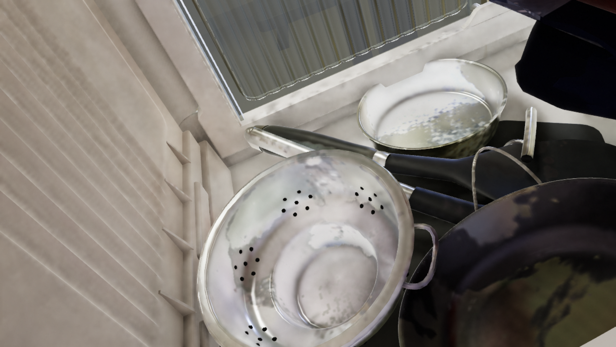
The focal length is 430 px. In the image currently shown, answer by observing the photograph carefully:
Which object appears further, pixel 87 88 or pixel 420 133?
pixel 420 133

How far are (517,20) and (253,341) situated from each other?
0.278 m

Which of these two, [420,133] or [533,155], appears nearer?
[533,155]

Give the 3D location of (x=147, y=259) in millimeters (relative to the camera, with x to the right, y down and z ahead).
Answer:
(-66, 36, 179)

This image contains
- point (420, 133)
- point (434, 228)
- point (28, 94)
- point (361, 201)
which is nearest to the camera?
point (28, 94)

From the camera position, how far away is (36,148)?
0.452ft

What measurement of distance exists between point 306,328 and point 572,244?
11.2 cm

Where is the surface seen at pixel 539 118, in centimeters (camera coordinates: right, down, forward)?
(14.6, -3.4, 27.1)

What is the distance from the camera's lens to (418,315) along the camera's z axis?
157 mm

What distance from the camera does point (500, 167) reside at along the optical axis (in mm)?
230

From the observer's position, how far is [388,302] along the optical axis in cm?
15.3

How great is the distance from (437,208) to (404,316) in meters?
0.080

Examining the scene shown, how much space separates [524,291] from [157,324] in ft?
0.445

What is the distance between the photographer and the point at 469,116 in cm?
29.0

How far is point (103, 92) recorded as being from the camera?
0.199 meters

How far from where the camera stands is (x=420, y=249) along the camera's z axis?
0.232 metres

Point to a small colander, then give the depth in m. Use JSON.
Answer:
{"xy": [314, 264], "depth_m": 0.234}

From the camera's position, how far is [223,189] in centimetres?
30.0
